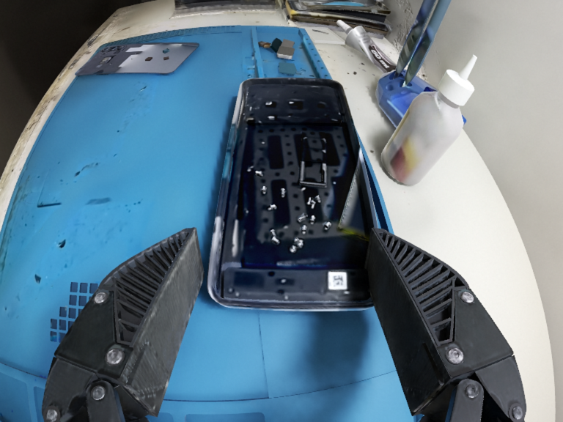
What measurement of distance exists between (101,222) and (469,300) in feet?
0.615

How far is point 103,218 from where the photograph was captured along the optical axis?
0.136 m

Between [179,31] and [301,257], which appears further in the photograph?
[179,31]

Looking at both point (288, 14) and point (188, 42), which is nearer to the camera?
point (188, 42)

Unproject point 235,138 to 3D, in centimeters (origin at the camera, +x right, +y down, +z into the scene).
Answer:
(-2.8, -4.5, 15.3)

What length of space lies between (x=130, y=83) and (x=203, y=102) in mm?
94

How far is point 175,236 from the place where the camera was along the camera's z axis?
96 mm

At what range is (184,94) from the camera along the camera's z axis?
198 millimetres

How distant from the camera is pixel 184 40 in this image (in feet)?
0.828

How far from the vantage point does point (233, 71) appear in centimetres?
22.0

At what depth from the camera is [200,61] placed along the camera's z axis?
227 mm

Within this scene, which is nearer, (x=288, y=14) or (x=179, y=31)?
(x=179, y=31)

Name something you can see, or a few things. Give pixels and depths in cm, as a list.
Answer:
- small stepped block (285, 53): 23.4 cm
- dark phone case (375, 12): 27.3 cm
- white bottle (435, 128): 12.6 cm
- grey phone back cover (112, 61): 22.0 cm

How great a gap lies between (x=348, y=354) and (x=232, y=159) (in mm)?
124

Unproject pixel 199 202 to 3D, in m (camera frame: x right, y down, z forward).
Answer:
(-0.050, -0.005, 0.149)

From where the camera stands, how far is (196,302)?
0.398 feet

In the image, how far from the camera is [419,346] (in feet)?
0.185

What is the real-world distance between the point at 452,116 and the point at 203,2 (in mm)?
394
